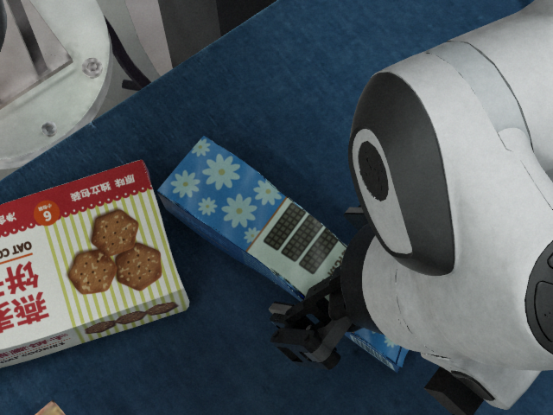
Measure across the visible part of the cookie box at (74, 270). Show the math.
True span ≈ 10.9 cm
Edges: (48, 188), (96, 338)
Span in the image = √((96 - 48)² + (338 - 188)²) = 157 px
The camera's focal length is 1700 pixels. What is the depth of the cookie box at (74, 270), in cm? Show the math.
Distance = focal length · true span / span in the image = 1700 · 10.9 / 157 = 118.0 cm
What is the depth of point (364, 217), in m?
1.140
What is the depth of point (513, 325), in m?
0.848
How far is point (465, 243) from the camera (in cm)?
86.5
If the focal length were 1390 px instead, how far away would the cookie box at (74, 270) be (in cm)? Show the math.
Distance = focal length · true span / span in the image = 1390 · 10.9 / 157 = 96.5 cm
